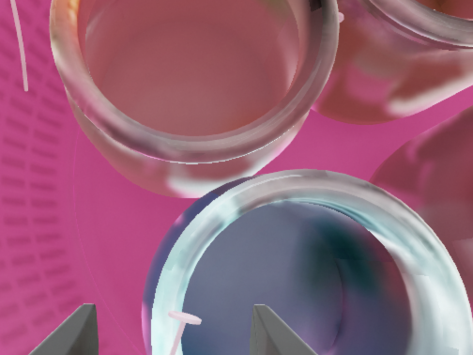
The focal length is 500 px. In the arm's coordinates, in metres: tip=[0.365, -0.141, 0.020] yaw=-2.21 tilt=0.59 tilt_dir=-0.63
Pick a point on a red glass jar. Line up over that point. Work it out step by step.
Red glass jar: at (198, 42)
Where the gripper would land: (174, 322)
Gap right in the picture ≈ 0.009 m
Gap up in the picture ≈ 0.107 m
Picture right, in the arm's axes = (cos(yaw), sin(yaw)) = (cos(-2.21), sin(-2.21)) = (-0.597, -0.803)
Picture up, in the arm's axes = (-sin(yaw), cos(yaw)) = (0.803, -0.597)
Move = gap right · picture right + gap up · picture up = 0.009 · (-0.597, -0.803) + 0.107 · (0.803, -0.597) = (0.081, -0.071) m
Goal = tip + move = (0.365, -0.141) + (0.081, -0.071) = (0.446, -0.212) m
Length of the move = √(0.081² + (-0.071)²) = 0.108 m
Lined up to begin with (within 0.02 m)? 0.108 ≥ 0.02, so no
